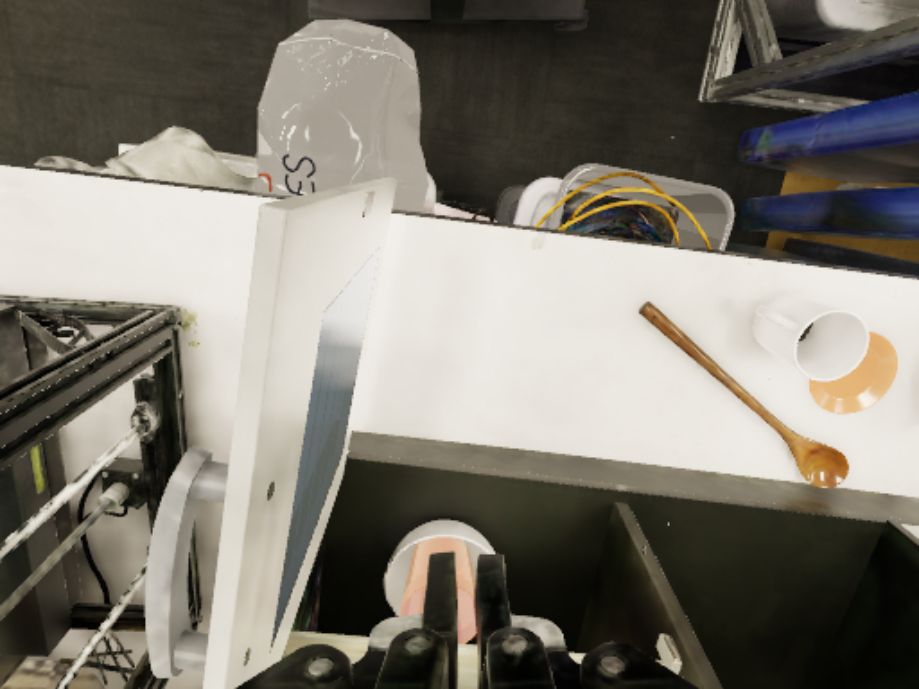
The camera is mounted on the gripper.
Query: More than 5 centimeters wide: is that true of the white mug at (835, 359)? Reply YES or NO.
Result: YES
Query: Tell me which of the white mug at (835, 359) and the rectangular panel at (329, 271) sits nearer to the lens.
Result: The rectangular panel
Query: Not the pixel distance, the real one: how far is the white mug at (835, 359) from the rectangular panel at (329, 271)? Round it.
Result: Roughly 53 centimeters
